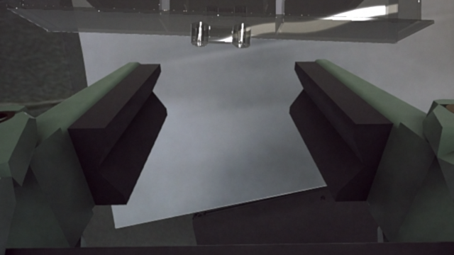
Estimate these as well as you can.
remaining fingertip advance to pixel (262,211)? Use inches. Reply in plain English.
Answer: That'd be 10.1 inches.
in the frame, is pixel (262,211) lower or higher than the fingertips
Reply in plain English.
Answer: In the frame, pixel (262,211) appears lower than the fingertips.
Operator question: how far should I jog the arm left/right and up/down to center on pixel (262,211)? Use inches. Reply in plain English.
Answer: Move 2.8 inches right and 13.9 inches down to align with pixel (262,211).
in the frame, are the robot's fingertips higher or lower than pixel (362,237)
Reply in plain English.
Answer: The robot's fingertips are higher in the frame.
